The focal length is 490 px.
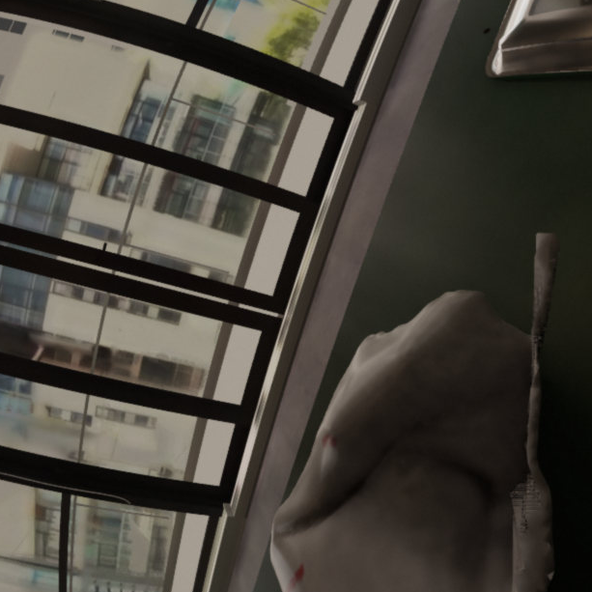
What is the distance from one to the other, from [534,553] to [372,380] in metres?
0.112

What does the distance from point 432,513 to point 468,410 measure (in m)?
0.037

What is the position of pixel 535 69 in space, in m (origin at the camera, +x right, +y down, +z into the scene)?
(0.134, -0.138, 0.242)

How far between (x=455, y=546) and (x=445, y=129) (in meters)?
0.282

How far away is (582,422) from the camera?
16.4 cm

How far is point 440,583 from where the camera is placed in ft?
0.353

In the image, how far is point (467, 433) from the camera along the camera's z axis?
152 mm

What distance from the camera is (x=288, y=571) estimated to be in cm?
17.1

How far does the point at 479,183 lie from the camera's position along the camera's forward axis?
270 millimetres

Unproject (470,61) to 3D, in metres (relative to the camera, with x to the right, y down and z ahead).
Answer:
(0.120, -0.175, 0.314)

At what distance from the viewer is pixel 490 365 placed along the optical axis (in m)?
0.149

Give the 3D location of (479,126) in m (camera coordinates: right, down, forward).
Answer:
(0.113, -0.111, 0.284)

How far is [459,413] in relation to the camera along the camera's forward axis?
0.153m

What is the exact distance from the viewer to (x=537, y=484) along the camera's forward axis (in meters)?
0.054

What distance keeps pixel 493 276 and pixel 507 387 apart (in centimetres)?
10.2

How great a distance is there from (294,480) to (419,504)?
27.2cm

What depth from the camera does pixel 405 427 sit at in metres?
0.159
